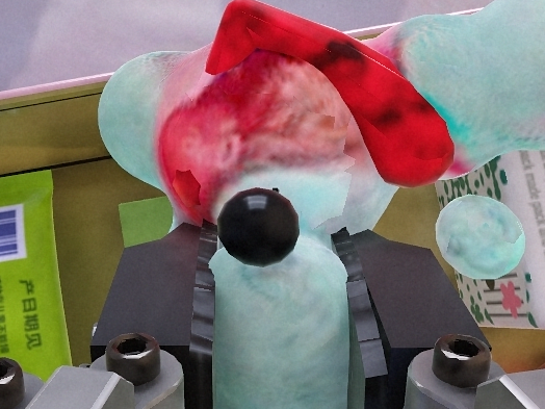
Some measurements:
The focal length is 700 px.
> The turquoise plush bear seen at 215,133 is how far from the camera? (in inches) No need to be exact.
About 4 inches.
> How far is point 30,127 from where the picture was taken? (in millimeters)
About 181 millimeters.
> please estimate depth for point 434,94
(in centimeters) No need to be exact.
About 10 centimeters.
